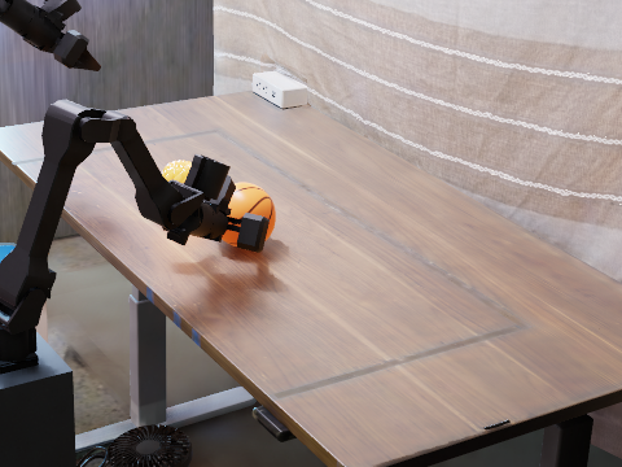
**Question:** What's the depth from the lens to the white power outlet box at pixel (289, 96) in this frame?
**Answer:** roughly 3.23 metres

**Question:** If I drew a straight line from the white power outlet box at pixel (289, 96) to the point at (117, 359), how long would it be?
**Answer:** roughly 1.07 metres

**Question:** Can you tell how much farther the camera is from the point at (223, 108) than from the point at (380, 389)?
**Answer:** roughly 1.13 metres

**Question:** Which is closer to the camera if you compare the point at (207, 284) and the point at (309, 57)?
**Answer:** the point at (207, 284)

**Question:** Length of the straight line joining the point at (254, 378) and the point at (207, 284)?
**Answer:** roughly 0.32 metres

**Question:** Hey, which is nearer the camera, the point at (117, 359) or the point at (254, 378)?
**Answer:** the point at (254, 378)

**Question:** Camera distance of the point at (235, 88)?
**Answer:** roughly 3.48 metres

